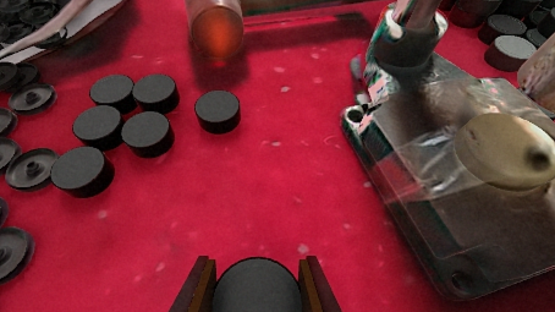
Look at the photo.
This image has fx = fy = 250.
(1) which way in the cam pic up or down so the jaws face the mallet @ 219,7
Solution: up
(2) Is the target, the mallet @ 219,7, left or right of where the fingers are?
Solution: left
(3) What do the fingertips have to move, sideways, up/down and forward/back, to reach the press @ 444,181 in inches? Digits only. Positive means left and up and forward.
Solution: -4.1, 1.0, 1.9
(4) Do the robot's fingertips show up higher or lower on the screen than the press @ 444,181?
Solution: lower
